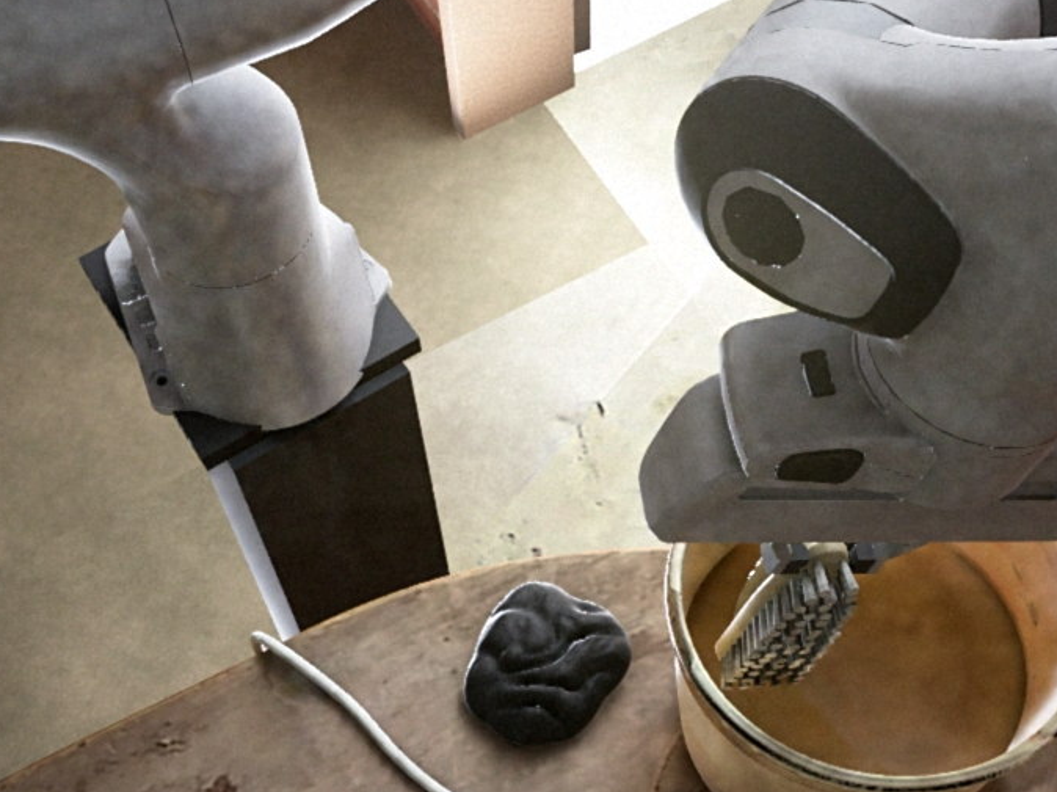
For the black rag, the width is 8.4 centimeters.
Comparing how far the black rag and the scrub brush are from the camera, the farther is the black rag.
